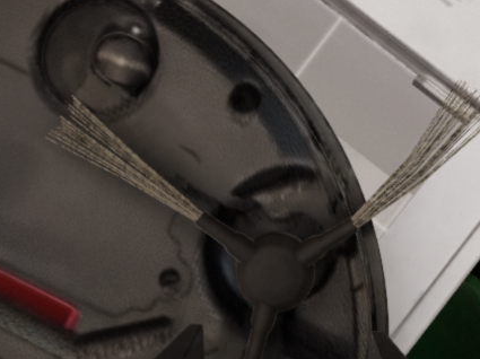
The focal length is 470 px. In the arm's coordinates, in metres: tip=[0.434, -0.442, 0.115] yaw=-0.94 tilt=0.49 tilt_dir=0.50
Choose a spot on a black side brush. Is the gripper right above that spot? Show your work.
Black side brush: pixel (265, 261)
Where the gripper would land: (279, 303)
Gap right in the image ≈ -0.005 m
Gap up in the image ≈ 0.014 m
Image right, in the arm's axes = (cos(yaw), sin(yaw)) = (cos(-0.94), sin(-0.94)) = (0.590, -0.808)
Image up, in the arm's axes = (-sin(yaw), cos(yaw)) = (0.808, 0.590)
Move = gap right × image right + gap up × image up = -0.005 × (0.590, -0.808) + 0.014 × (0.808, 0.590) = (0.008, 0.012) m
New position = tip + move = (0.434, -0.442) + (0.008, 0.012) = (0.442, -0.430) m
Distance to move = √(0.008² + 0.012²) = 0.014 m
Lined up (within 0.02 m)? 0.014 < 0.02, so yes
